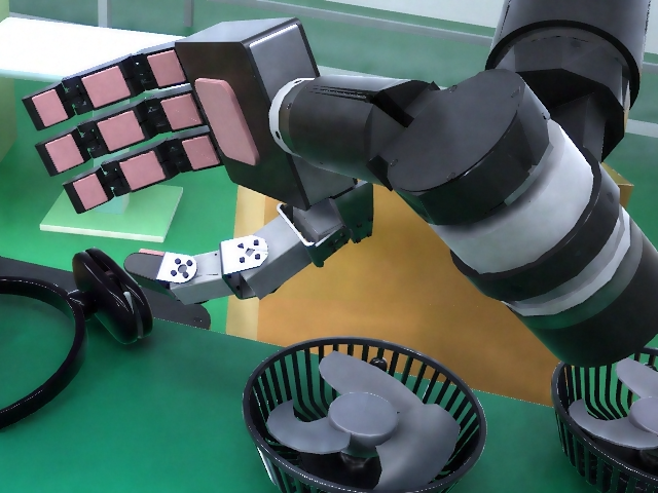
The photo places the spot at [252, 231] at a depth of 134.2 centimeters.
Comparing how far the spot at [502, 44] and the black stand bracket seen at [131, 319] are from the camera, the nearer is the spot at [502, 44].
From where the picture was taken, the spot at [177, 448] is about 53.4 centimeters away.
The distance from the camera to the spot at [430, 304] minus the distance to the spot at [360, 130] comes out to 90.0 centimeters.
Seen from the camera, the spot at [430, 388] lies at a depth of 56.1 centimeters.
